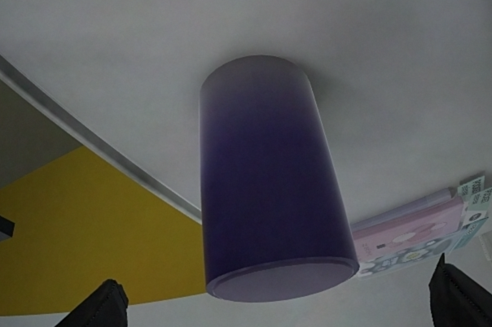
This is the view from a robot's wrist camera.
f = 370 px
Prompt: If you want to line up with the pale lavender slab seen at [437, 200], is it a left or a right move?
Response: right

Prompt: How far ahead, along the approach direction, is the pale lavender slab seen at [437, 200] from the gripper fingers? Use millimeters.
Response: 150 millimeters

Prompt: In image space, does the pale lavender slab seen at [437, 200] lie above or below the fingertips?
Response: above

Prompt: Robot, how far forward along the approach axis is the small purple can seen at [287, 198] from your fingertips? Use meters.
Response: 0.022 meters

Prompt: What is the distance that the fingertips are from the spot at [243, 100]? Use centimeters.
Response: 6.9 centimeters

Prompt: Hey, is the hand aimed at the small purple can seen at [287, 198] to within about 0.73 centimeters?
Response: no

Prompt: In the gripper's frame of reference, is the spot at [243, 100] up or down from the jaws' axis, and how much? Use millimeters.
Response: up 33 millimeters

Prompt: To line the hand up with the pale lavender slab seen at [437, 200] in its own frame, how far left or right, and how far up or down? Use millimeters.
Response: right 137 millimeters, down 92 millimeters

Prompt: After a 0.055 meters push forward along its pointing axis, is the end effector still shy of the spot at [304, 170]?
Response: no

